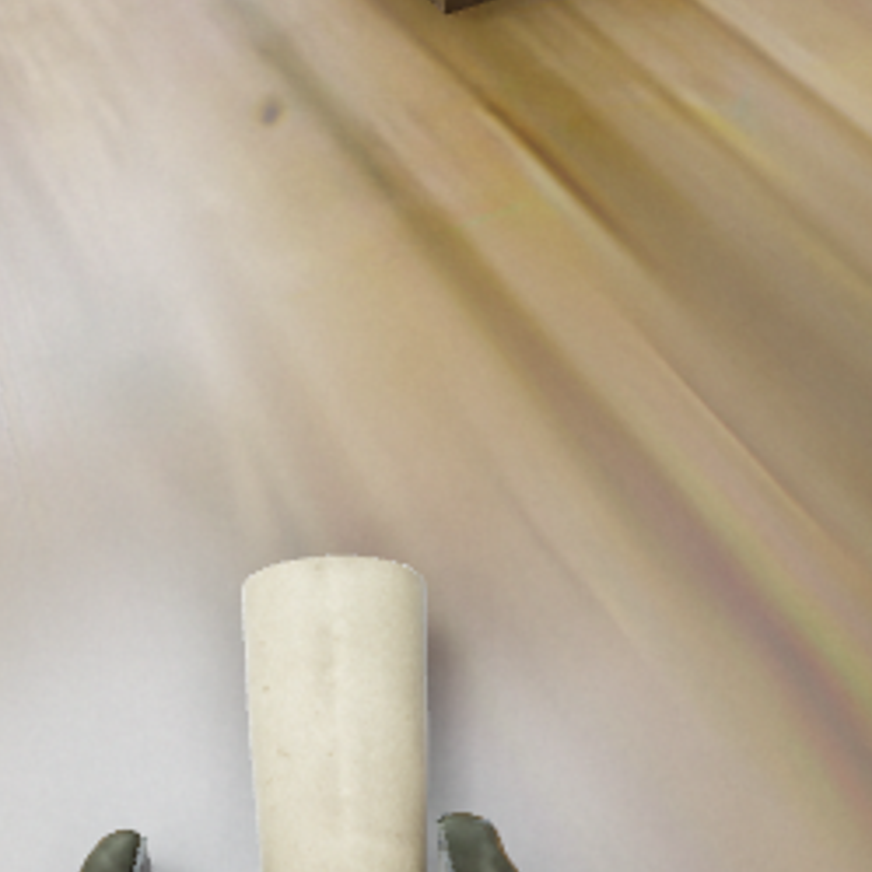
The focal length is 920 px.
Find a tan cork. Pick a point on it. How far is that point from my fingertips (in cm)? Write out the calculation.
Where the fingertips would meet: pixel (295, 866), depth ≈ 9.3 cm
Tan cork: pixel (313, 810), depth ≈ 8.7 cm
Ahead = object depth - fingertip depth = 8.7 - 9.3 = -0.6 cm
Right of the fingertips ≈ 0.2 cm
Down from the fingertips ≈ -0.8 cm
Distance = √(ahead² + right² + down²) = √((-0.6)² + 0.2² + (-0.8)²) = 1.0 cm
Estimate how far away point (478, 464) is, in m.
0.127
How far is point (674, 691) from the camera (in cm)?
10.7
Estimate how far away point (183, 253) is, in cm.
15.3
